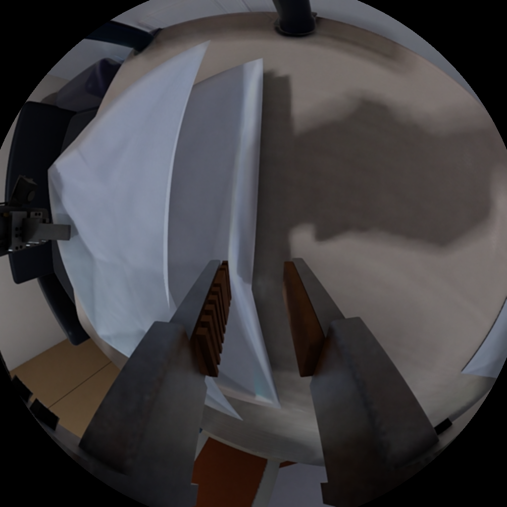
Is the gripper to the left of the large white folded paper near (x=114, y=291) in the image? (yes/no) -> no
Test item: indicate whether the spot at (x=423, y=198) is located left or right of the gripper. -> right
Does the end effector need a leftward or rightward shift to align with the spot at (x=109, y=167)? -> left
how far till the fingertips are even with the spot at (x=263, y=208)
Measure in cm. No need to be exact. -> approx. 5 cm
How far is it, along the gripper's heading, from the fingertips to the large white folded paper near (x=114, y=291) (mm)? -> approx. 51 mm
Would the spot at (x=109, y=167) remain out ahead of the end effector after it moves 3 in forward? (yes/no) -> no
